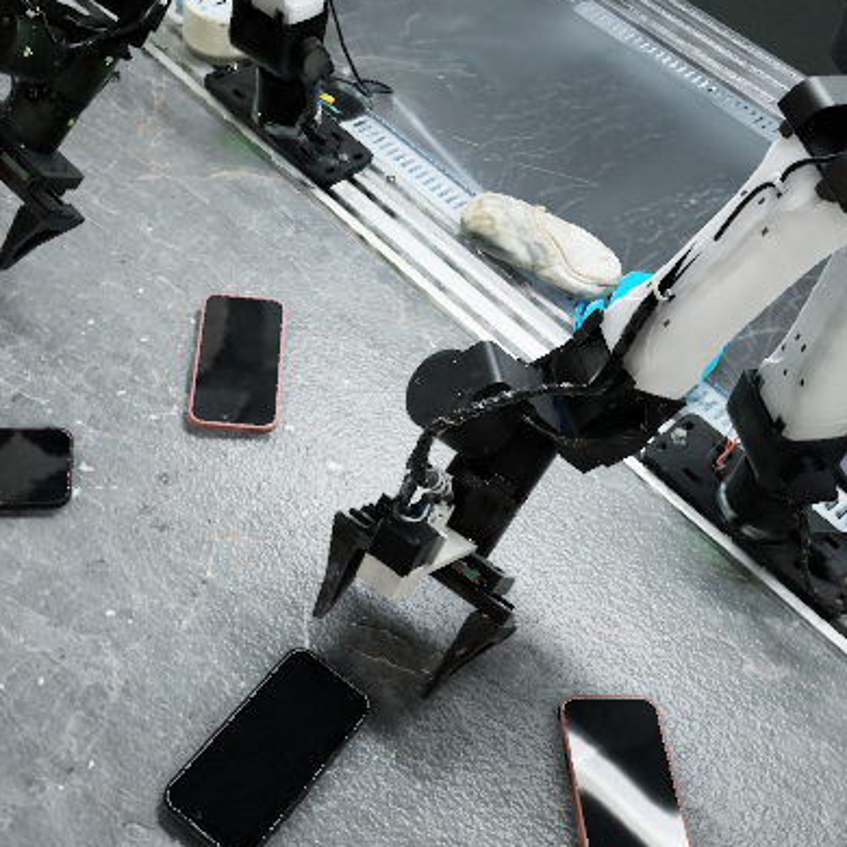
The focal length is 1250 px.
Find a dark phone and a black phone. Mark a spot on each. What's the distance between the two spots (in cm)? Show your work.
Dark phone: at (643, 791), depth ≈ 86.0 cm
Black phone: at (287, 717), depth ≈ 87.0 cm
Difference across the image ≈ 25.0 cm
Depth difference = 87.0 - 86.0 = 1.0 cm
Distance = √(difference across the image² + depth difference²) = √(25.0² + 1.0²) = 25.0 cm
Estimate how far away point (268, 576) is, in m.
0.953
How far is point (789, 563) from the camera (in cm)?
99.3
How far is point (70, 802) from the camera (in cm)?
82.7
